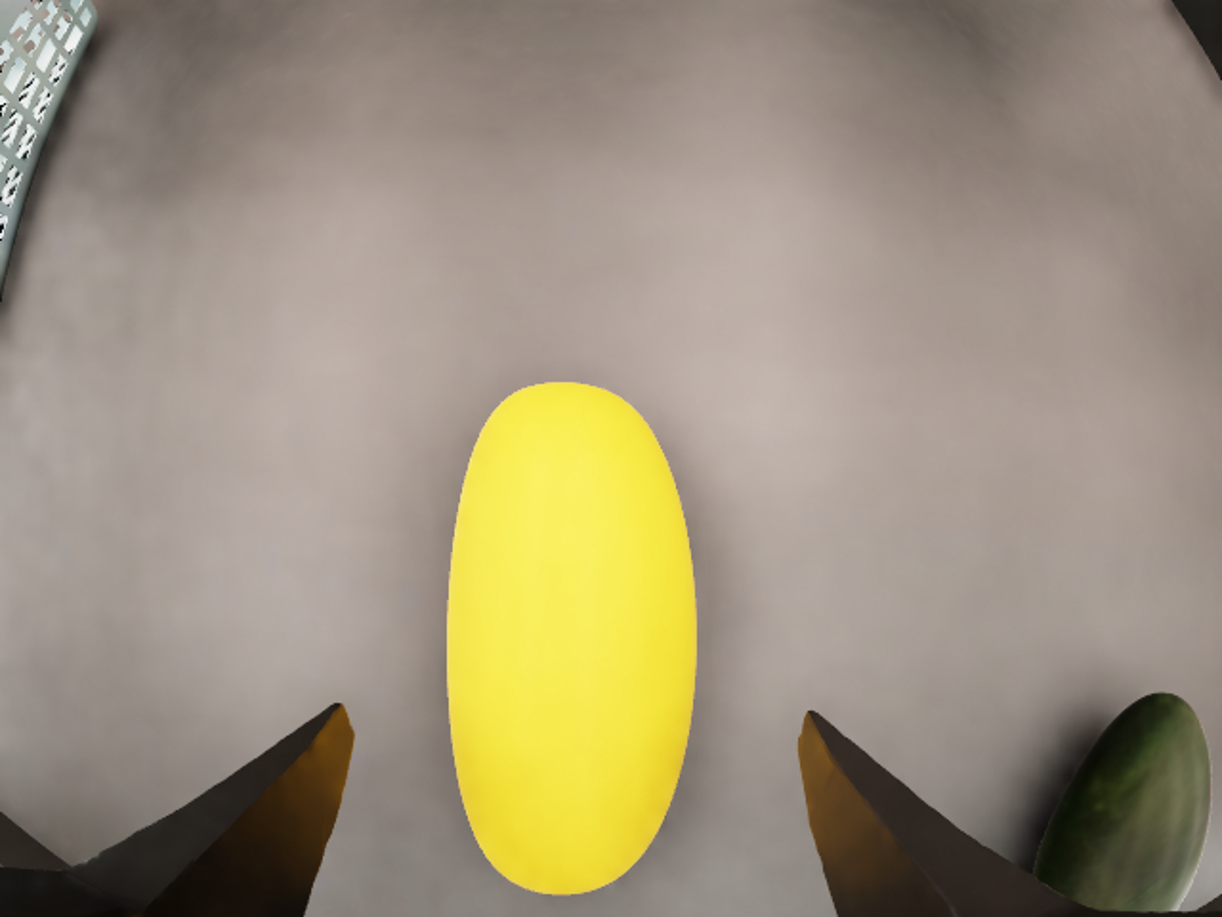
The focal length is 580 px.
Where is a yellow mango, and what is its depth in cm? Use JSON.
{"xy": [589, 558], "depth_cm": 10.6}
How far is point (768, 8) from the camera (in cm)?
20.0
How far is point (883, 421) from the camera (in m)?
0.17
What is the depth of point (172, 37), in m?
0.20
